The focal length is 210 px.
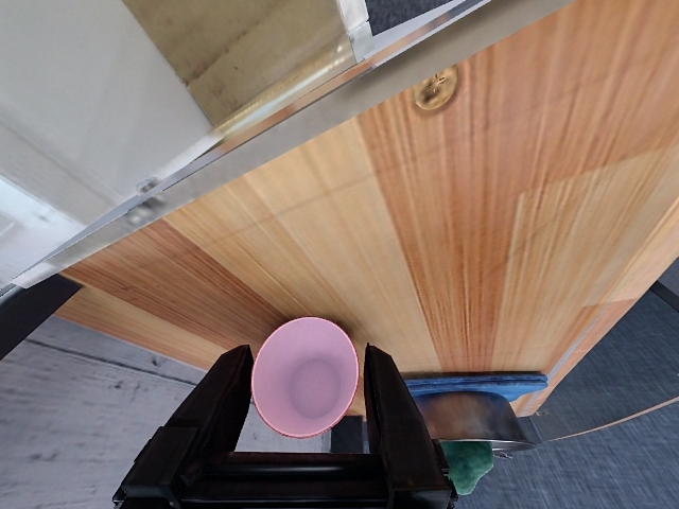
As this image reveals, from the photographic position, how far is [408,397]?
0.257ft

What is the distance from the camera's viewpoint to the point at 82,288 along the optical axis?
0.088 m

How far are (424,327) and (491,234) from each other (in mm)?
59

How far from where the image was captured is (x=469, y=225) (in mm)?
59

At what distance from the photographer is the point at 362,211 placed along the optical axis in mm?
57

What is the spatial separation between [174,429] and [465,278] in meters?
0.110

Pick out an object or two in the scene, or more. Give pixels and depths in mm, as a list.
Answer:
- cup (318, 352): 125 mm
- silver metal pan (493, 409): 138 mm
- blue cloth (511, 389): 142 mm

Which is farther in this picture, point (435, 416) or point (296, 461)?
point (435, 416)

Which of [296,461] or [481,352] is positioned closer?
[296,461]

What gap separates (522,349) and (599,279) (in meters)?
0.065

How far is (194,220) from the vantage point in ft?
0.199

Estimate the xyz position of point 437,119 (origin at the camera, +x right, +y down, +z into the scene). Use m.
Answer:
(0.020, -0.027, 0.041)

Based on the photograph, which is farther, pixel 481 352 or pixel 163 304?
pixel 481 352

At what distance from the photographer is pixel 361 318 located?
0.325 feet

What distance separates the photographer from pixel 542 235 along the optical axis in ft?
0.201

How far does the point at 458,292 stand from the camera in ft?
0.268

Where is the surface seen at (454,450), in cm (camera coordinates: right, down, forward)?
(7.9, 13.4, 14.2)

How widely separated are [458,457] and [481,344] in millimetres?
88
